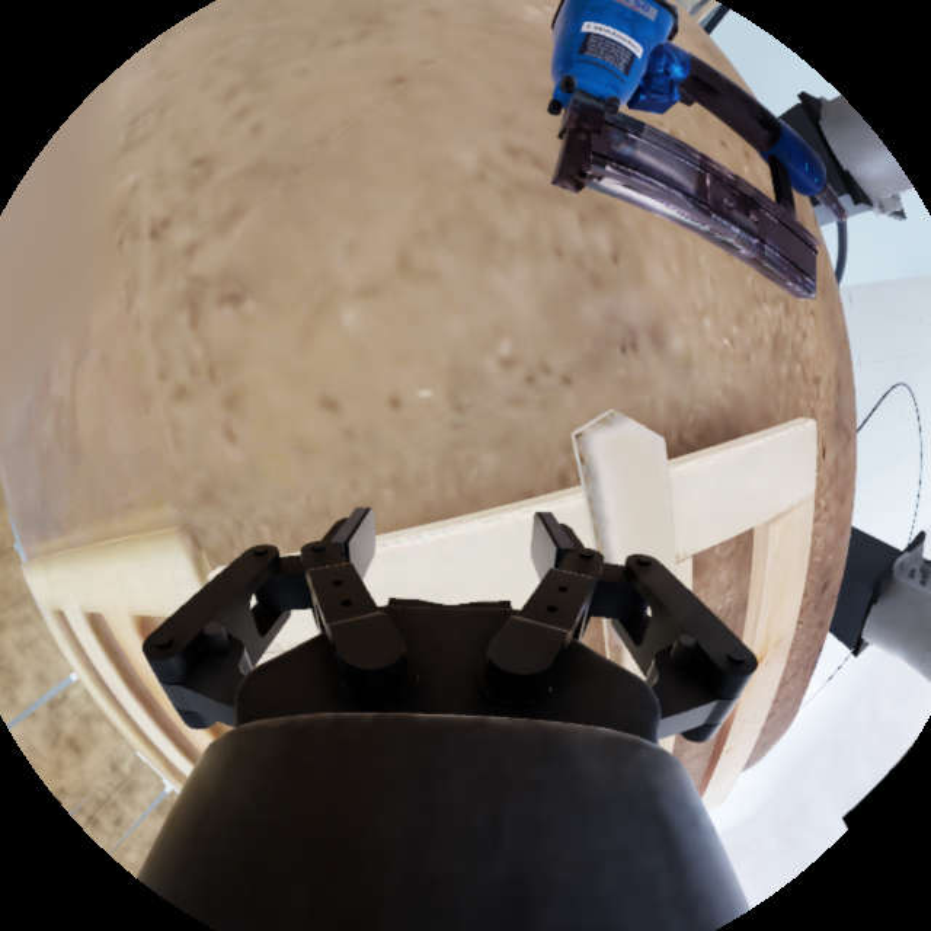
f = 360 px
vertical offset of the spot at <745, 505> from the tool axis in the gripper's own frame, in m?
You'd move 0.020m down.
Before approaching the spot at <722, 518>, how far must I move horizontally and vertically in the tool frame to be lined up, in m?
It's 0.201m to the right and 0.029m down.
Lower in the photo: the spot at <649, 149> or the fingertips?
The fingertips are lower in the photo.
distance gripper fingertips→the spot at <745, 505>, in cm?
About 23.5cm.
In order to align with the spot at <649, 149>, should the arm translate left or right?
right
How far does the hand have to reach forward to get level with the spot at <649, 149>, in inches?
Estimated 2.0in.
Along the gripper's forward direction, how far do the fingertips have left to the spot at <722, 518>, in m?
0.065m along the approach axis.
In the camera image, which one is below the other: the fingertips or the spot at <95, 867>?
The spot at <95, 867> appears below the fingertips in the camera image.
